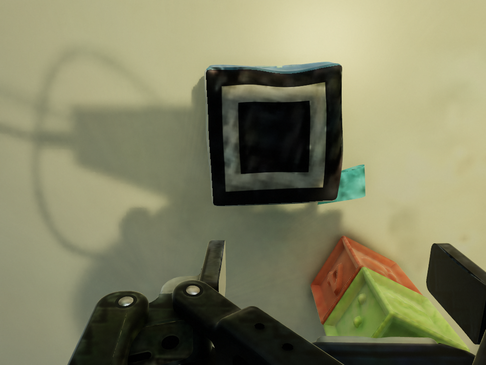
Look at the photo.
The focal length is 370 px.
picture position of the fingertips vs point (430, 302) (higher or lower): higher
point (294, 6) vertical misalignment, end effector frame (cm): up 12.6
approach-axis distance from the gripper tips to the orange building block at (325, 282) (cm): 11.9
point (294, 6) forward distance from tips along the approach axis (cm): 13.5
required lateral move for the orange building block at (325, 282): right
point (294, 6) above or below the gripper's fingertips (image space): above
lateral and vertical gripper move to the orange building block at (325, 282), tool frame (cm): right 3.1; down 8.6
